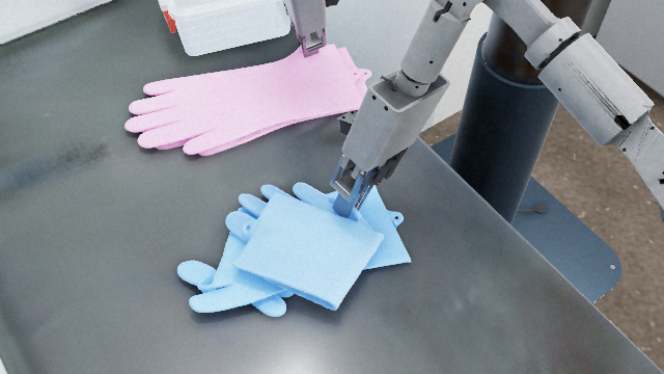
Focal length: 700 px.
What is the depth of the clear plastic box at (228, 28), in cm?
106.4
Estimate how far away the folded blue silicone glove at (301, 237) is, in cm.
86.1
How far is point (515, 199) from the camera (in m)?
1.330
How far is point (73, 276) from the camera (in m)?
0.837
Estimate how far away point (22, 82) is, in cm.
103.0
